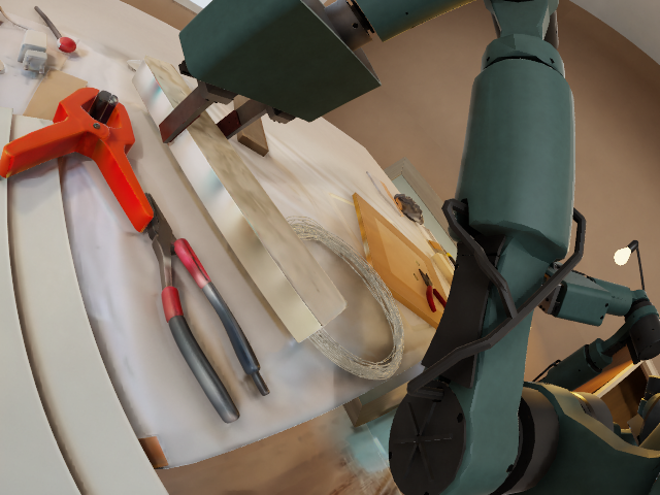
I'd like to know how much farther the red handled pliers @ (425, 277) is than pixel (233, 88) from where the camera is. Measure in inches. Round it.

In this image, the red handled pliers @ (425, 277) is behind pixel (233, 88) by roughly 17 inches.

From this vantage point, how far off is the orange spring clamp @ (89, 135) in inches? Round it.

Looking through the camera, the orange spring clamp @ (89, 135) is about 8 inches away.

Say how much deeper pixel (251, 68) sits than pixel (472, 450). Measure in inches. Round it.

Pixel (251, 68) is more remote from the camera than pixel (472, 450) by 3 inches.

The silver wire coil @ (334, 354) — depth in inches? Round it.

The estimated depth of the silver wire coil @ (334, 354) from the camera is 11 inches.

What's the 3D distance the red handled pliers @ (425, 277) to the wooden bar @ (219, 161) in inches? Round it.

A straight line from the red handled pliers @ (425, 277) to the wooden bar @ (219, 161) would be 19 inches long.

